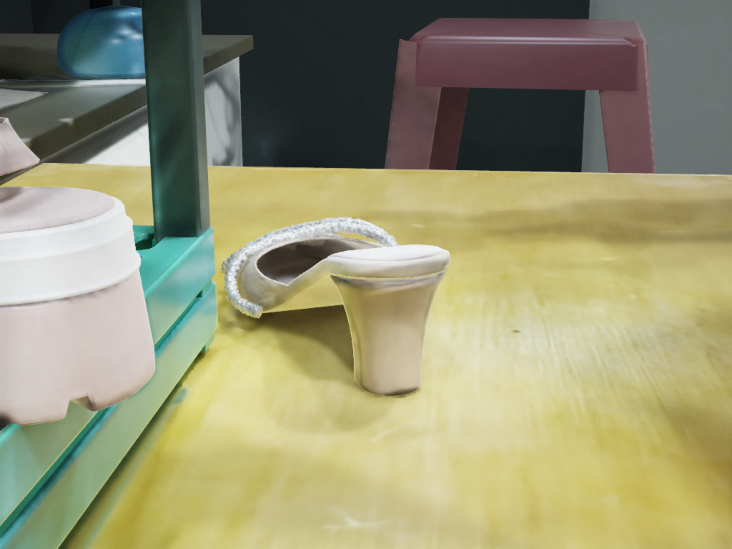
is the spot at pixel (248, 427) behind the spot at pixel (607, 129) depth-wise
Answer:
no
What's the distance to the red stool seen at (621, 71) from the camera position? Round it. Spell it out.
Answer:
one hundred sixty-four centimetres
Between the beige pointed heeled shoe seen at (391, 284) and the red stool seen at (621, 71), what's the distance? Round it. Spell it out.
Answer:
one hundred eighteen centimetres
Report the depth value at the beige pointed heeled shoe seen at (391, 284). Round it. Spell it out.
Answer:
fifty-five centimetres
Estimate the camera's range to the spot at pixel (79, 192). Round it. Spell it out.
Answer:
forty-one centimetres
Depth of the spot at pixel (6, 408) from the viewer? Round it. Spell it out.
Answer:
thirty-seven centimetres
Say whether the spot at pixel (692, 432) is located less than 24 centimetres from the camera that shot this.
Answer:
no
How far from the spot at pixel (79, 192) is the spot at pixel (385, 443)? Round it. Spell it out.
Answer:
nineteen centimetres
